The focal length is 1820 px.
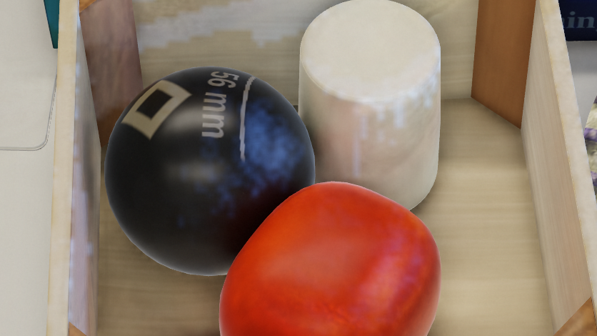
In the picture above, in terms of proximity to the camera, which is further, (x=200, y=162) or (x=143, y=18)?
(x=143, y=18)

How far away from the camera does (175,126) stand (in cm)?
45.8

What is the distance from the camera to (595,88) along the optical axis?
21.20 inches

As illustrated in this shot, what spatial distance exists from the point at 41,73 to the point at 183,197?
10.6cm

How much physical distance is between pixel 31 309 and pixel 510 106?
147 mm

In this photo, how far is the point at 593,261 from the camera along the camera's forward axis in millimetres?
424

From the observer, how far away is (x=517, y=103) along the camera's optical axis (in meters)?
0.517

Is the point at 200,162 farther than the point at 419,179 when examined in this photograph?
No

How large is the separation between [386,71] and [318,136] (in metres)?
0.027

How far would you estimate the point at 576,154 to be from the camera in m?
0.443

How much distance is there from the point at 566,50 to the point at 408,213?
0.059 m

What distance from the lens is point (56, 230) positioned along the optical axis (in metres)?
0.433

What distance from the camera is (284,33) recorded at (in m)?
0.507

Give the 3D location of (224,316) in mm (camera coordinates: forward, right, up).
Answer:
(445, -18, -36)

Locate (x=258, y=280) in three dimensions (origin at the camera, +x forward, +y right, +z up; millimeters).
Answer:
(438, -10, -27)

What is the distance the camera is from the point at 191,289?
0.492m

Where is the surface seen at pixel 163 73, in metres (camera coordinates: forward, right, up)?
(0.518, -0.038, 0.027)

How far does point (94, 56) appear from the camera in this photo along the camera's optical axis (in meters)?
0.495

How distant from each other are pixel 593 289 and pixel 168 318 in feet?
0.406

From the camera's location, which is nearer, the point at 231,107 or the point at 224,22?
the point at 231,107

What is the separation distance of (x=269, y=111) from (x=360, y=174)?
0.118 feet
